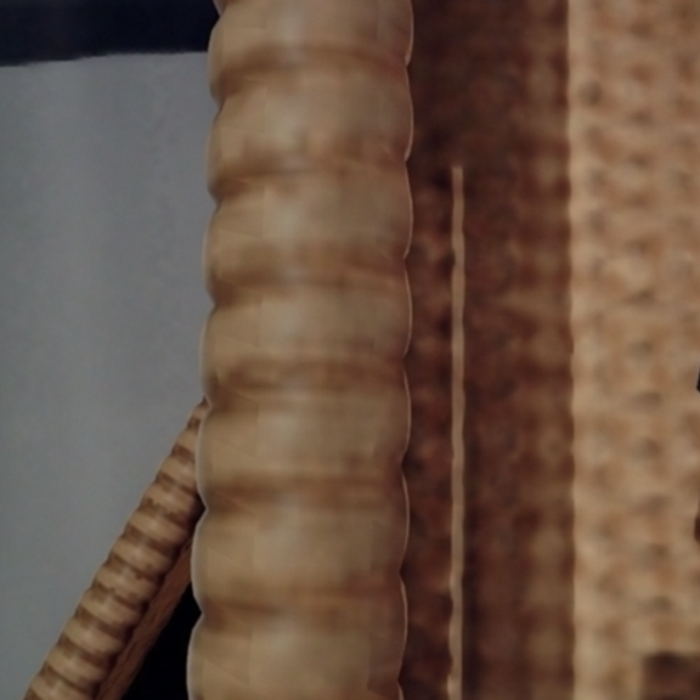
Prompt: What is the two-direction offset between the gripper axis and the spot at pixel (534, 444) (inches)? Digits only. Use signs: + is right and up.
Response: (1.9, -2.0)

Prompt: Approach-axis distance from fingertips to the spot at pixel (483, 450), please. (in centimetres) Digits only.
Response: 7.5

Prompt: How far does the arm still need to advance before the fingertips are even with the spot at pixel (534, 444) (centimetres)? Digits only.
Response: 7.5

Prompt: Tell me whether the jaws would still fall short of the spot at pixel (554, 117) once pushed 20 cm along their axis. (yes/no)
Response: No

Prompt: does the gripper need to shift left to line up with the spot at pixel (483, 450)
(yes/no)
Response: No

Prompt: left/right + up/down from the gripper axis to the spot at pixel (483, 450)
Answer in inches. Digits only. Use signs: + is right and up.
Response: (1.6, -2.1)

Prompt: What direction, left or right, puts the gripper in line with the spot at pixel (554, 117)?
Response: right

